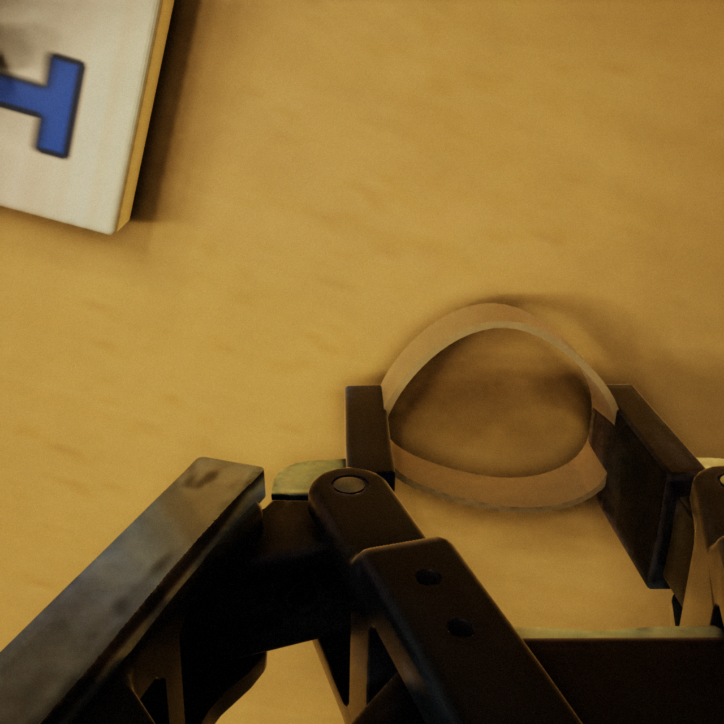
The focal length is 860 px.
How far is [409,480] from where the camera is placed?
0.523 ft

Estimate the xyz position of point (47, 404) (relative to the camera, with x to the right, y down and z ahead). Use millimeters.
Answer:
(-63, 9, 173)

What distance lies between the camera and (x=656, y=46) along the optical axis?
0.153 m

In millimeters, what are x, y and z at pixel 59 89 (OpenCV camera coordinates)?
(-49, -44, 139)

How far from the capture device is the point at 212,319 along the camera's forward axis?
16.8cm

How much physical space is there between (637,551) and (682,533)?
15 mm

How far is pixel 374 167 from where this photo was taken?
0.520 ft

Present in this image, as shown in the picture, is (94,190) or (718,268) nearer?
(94,190)

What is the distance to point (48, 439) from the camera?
0.576 feet

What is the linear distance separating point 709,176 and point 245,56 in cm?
8.9

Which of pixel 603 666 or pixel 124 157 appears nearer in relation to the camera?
pixel 603 666

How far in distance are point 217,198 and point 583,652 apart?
0.104 meters

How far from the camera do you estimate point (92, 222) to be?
14.6 cm

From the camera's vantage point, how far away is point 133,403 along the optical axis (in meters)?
0.173

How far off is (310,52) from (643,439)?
0.088 meters

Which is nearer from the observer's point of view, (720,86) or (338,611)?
(338,611)

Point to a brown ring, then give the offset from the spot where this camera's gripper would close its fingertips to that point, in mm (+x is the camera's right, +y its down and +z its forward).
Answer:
[500, 494], offset (2, 13, -5)

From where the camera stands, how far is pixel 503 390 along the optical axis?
6.92 inches
